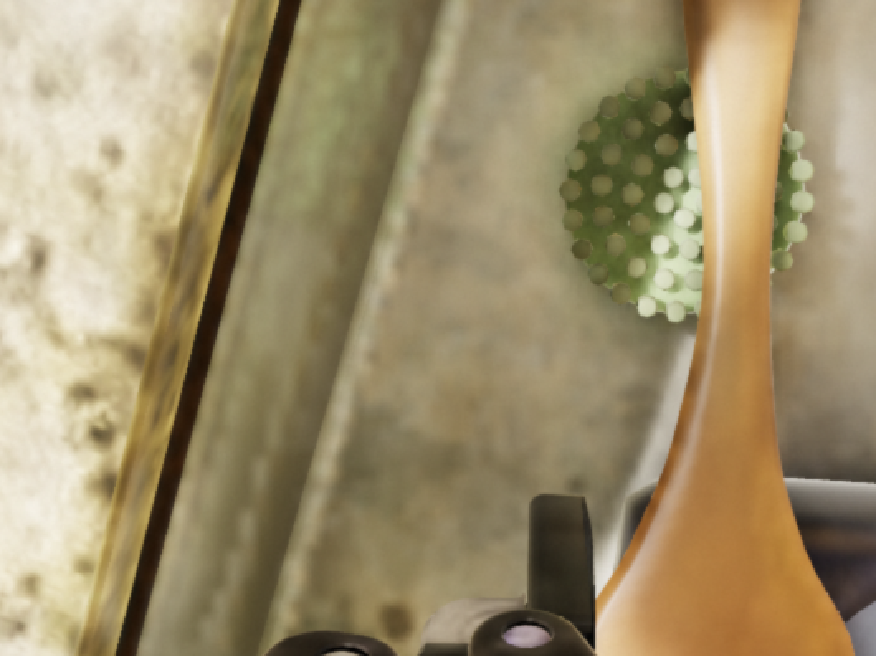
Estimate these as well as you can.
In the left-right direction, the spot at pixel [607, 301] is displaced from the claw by 16 millimeters left.
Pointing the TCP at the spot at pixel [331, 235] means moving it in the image up.
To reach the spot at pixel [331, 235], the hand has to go left.
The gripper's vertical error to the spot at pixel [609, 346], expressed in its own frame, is 15 millimeters down.
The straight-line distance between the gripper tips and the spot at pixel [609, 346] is 164 millimeters.
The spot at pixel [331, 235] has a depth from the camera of 260 millimeters.
